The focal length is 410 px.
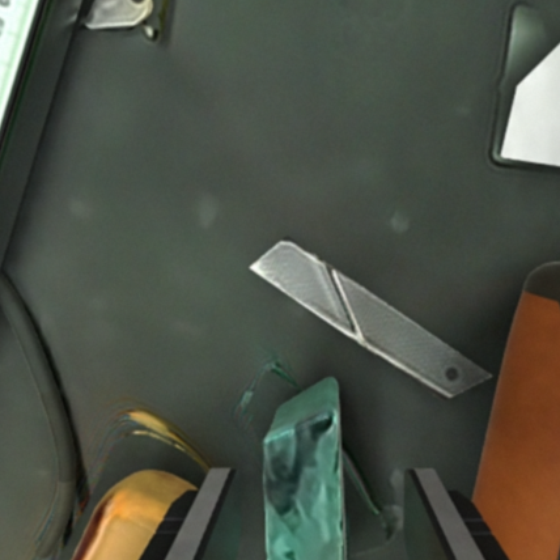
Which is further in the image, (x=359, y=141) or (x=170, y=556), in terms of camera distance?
(x=359, y=141)

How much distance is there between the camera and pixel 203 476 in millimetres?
164

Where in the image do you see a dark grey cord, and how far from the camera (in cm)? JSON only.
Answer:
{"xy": [64, 452], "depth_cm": 16.7}

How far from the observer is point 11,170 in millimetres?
152

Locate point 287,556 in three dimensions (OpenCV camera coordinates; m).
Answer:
(0.003, 0.085, 0.127)

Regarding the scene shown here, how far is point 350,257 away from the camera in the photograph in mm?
146

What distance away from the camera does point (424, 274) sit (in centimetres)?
14.1

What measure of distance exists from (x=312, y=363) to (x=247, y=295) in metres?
0.035

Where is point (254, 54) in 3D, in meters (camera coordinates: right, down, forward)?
(-0.009, -0.081, 0.146)

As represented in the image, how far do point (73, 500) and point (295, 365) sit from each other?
4.24 inches

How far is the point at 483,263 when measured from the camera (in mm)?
137

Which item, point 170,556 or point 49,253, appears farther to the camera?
point 49,253

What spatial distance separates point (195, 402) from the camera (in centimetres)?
16.2

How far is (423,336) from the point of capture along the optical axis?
14.1 cm

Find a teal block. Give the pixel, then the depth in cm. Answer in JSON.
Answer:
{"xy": [291, 542], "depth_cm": 12.6}

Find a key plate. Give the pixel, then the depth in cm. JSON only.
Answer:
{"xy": [131, 4], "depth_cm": 15.0}

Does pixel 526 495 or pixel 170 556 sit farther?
pixel 526 495

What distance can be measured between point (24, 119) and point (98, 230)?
0.044 metres

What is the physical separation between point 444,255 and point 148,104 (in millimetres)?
122

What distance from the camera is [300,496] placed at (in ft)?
0.405
